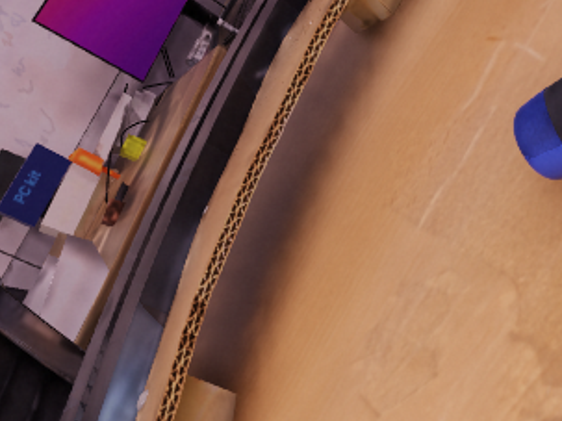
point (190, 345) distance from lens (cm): 31.2
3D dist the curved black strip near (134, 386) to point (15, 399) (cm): 32.5
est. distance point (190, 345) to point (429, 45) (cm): 22.1
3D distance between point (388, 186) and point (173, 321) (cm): 13.9
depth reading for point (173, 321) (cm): 33.0
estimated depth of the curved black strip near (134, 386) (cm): 31.5
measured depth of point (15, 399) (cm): 57.7
